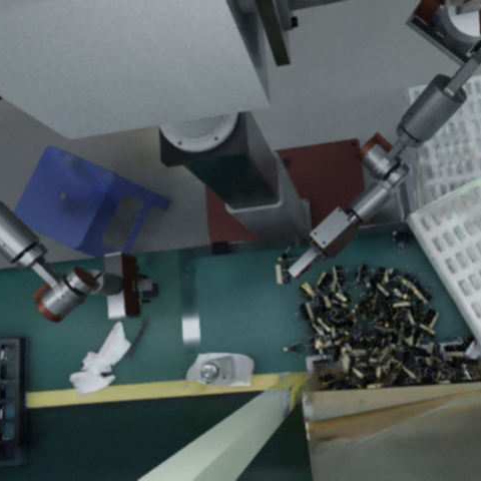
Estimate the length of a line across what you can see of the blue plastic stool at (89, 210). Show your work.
Actual size ~ 30.3 cm
Edge pixels: (71, 248), (109, 170)
Apparent size = sqrt((109 - 71)**2 + (248 - 170)**2) = 87 px
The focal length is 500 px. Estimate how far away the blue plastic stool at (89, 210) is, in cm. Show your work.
Distance from the camera = focal length * actual size / apparent size = 500 * 30.3 / 87 = 174.1 cm
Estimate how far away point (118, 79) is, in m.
0.543
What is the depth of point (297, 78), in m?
2.191
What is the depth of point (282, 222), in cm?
137.8
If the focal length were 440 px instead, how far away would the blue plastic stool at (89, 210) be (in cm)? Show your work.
Distance from the camera = focal length * actual size / apparent size = 440 * 30.3 / 87 = 153.2 cm
